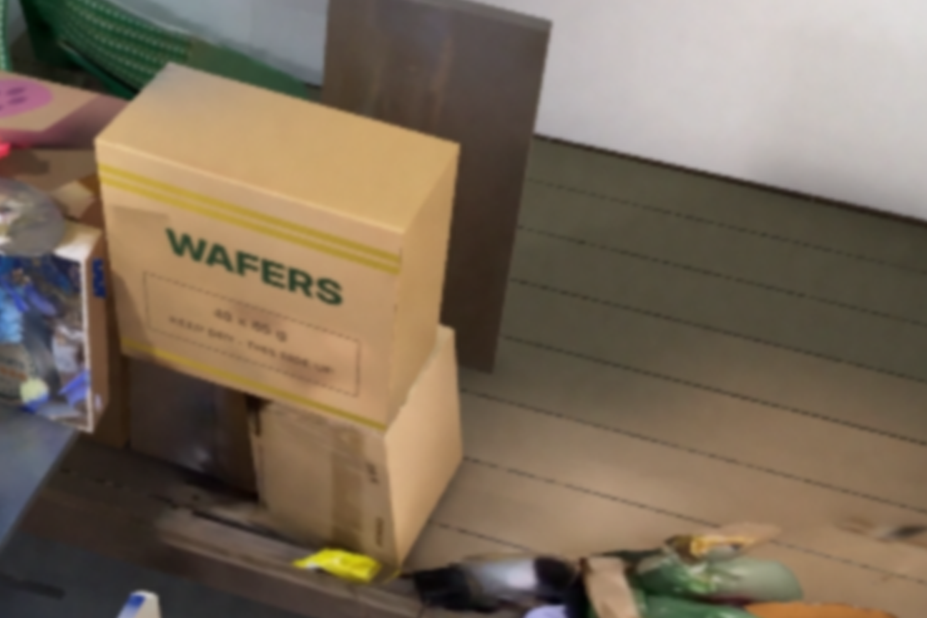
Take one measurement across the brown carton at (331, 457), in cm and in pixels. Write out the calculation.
Physical size ≈ 40.3 cm
Opposite edges: (253, 468), (462, 439)
Apparent size = √((462 - 253)² + (468 - 439)²) = 211 px
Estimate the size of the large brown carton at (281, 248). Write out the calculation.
Physical size ≈ 56.0 cm
Opposite edges: (103, 198), (442, 295)
Apparent size = √((442 - 103)² + (295 - 198)²) = 353 px
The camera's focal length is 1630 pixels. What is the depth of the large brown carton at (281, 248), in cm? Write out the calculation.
Depth = focal length × physical size / apparent size = 1630 × 56.0 / 353 = 258.6 cm
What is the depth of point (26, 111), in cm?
294.5
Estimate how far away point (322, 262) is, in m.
2.401
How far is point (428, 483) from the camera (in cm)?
290.6
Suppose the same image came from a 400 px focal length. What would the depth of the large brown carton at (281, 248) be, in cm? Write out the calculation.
Depth = focal length × physical size / apparent size = 400 × 56.0 / 353 = 63.5 cm
